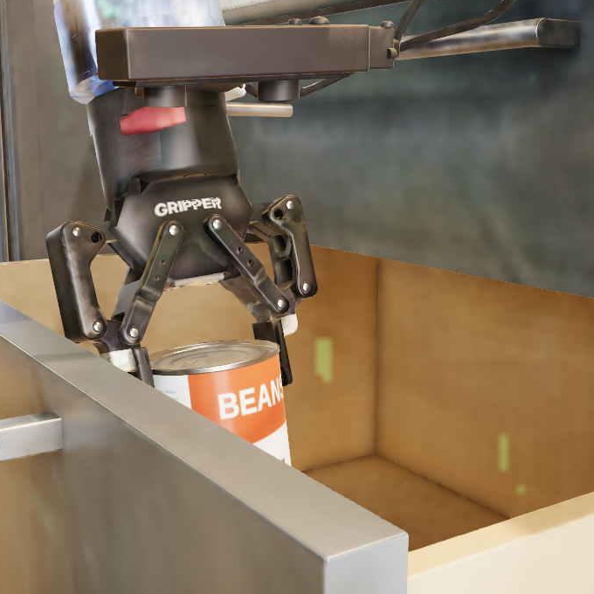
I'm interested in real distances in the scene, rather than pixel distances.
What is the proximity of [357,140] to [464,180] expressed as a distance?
0.104 meters

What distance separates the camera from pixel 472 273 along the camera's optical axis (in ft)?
1.731

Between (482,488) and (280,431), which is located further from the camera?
(482,488)

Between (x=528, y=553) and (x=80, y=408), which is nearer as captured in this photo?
(x=528, y=553)

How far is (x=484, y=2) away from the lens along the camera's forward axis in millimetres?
498

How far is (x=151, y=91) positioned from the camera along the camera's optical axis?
0.397 metres

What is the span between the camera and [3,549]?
420 millimetres

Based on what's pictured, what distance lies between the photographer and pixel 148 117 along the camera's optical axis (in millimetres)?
445

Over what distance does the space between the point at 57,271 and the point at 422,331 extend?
1.826 ft

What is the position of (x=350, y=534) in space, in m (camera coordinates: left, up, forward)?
(-0.012, -0.052, 0.199)

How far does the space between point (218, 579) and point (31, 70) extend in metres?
0.663

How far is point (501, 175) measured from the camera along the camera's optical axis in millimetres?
500

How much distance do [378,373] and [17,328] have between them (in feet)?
2.154

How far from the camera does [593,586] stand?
282 mm

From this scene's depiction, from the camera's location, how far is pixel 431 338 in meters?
0.935

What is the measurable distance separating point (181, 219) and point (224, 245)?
0.086 feet

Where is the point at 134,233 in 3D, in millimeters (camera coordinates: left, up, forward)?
(83, 32, 459)

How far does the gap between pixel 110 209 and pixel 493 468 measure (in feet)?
1.783

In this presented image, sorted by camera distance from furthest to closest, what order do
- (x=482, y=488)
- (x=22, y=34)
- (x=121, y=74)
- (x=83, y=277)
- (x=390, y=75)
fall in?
1. (x=482, y=488)
2. (x=22, y=34)
3. (x=390, y=75)
4. (x=83, y=277)
5. (x=121, y=74)

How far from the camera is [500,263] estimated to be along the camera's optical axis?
50.8cm

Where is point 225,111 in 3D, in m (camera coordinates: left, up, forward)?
(0.039, 0.101, 0.491)

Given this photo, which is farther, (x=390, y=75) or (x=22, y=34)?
(x=22, y=34)

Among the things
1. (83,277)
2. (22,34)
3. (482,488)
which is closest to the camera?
(83,277)
